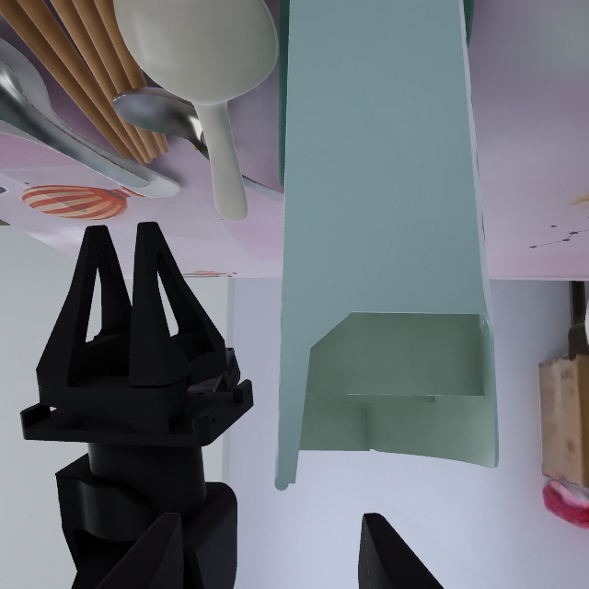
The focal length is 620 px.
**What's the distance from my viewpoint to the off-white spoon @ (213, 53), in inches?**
about 7.3 inches

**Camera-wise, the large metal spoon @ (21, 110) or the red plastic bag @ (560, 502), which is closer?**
the large metal spoon

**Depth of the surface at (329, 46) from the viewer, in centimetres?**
about 14.7 centimetres

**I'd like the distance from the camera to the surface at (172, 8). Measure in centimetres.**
about 17.5 centimetres

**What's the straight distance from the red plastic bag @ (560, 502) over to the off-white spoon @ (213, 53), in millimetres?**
about 1481 millimetres

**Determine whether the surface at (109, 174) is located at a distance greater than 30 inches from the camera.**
no

